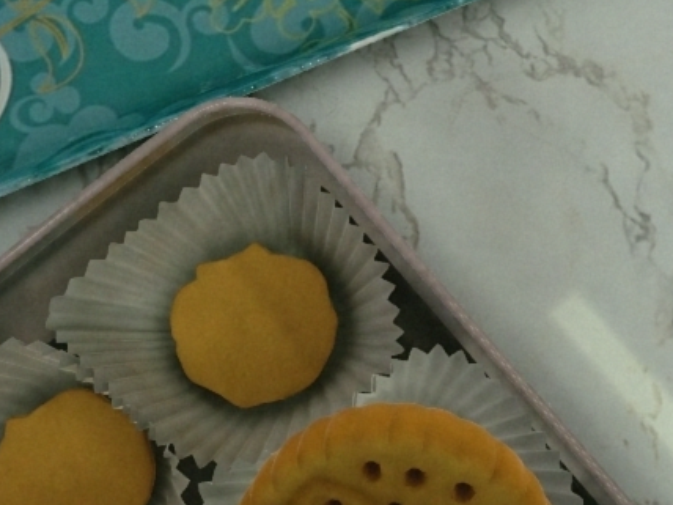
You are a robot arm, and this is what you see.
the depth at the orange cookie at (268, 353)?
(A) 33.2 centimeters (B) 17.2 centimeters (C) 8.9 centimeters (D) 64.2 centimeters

B

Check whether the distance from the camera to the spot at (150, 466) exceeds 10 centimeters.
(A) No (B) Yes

B

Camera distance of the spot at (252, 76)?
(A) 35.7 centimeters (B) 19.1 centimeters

B

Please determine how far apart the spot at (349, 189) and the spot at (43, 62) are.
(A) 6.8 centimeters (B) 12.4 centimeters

B

